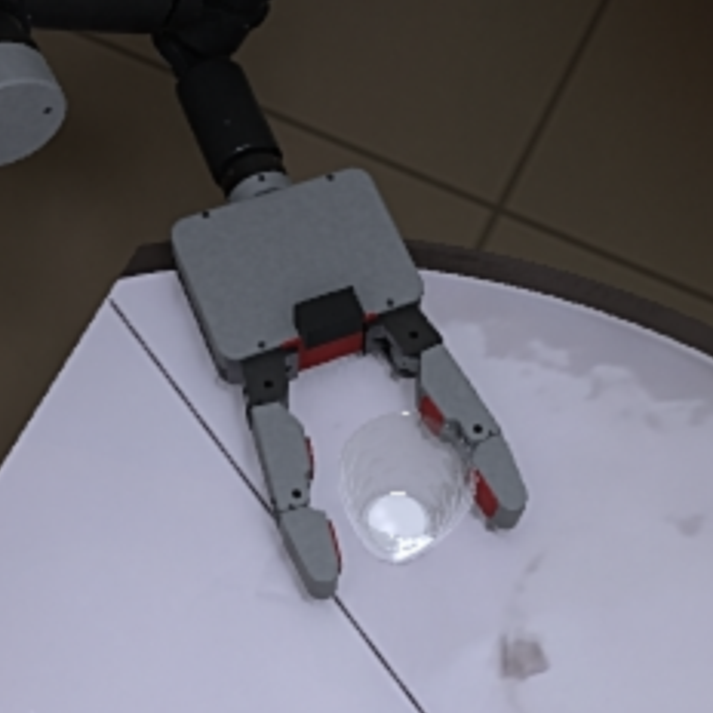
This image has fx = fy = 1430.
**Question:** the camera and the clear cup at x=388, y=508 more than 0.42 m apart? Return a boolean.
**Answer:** True

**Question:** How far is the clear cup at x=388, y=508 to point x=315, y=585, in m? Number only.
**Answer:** 0.093

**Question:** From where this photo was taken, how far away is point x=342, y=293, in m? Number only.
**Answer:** 0.916

